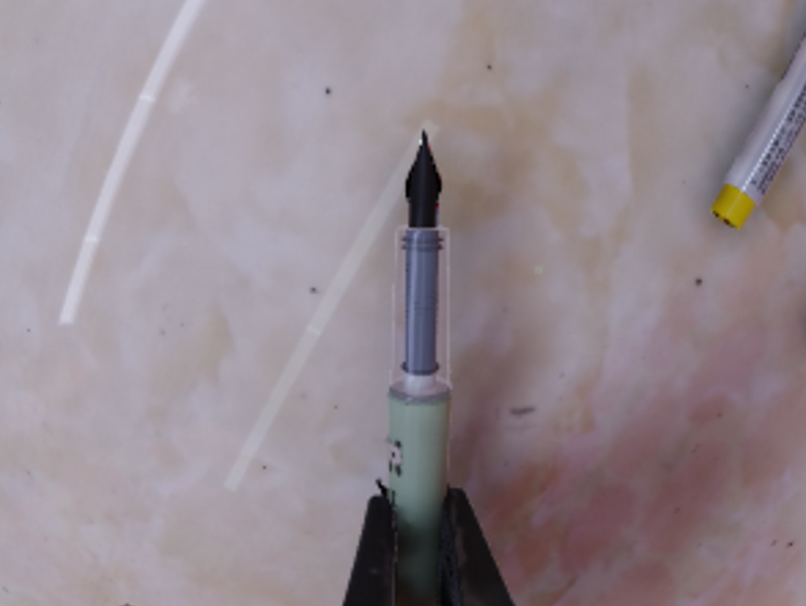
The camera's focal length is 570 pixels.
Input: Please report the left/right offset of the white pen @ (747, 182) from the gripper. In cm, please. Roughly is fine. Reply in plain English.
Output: The arm's lateral step to align the jaws with the white pen @ (747, 182) is 7 centimeters right.
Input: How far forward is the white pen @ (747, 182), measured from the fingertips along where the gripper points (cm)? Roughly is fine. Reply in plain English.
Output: The remaining forward travel before the fingers are even with the white pen @ (747, 182) is 4 centimeters.
